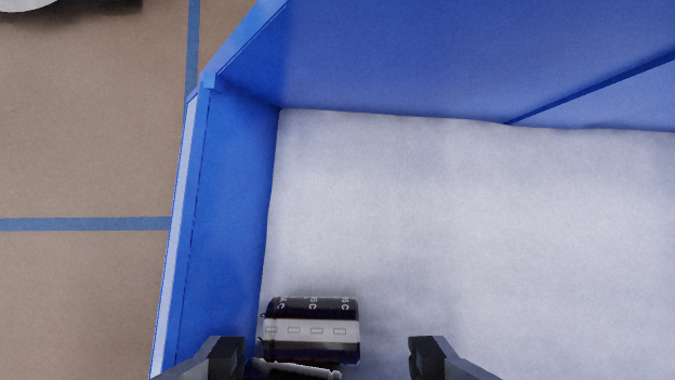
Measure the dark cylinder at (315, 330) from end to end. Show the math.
True span ≈ 4.6 cm
Opposite edges: (262, 329), (358, 331)
Apparent span = √((358 − 262)² + (331 − 329)²) = 96 px
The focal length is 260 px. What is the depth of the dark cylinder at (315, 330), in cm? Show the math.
Distance = focal length × true span / apparent span = 260 × 4.6 / 96 = 12.5 cm
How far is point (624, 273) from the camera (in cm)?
13.7
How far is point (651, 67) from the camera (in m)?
0.079
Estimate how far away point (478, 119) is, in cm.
15.4
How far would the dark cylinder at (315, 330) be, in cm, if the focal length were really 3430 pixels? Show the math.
Distance = focal length × true span / apparent span = 3430 × 4.6 / 96 = 164.4 cm
